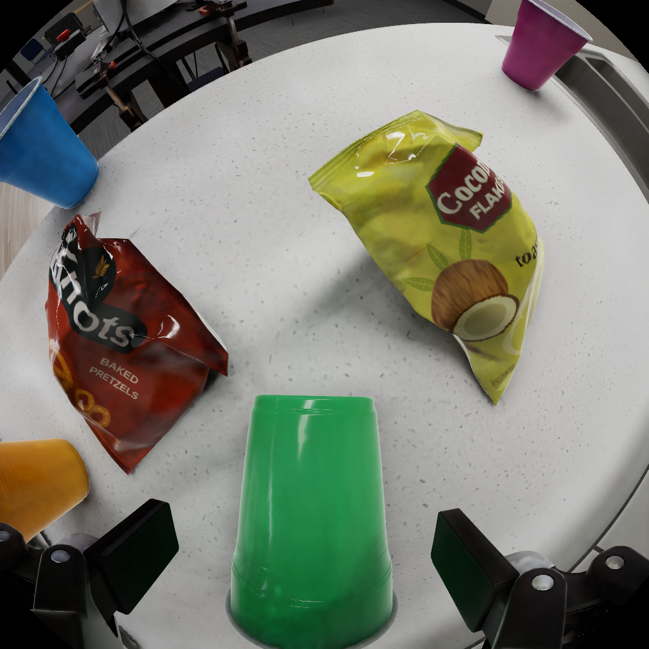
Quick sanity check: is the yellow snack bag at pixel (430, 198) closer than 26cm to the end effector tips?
yes

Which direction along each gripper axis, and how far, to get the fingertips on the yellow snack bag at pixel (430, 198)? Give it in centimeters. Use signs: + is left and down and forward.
-5.3, -12.5, 1.5

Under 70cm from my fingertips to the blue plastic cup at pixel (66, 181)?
yes

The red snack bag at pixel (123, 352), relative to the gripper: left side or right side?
left

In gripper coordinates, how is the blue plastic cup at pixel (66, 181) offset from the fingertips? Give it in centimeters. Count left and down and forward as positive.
21.3, -19.6, 4.7

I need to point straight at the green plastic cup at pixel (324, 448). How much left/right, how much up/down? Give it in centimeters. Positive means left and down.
-0.7, -2.4

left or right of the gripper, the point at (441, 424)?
right

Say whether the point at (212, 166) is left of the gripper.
yes

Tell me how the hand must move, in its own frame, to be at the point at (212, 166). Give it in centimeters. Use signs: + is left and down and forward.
7.8, -19.7, 7.9

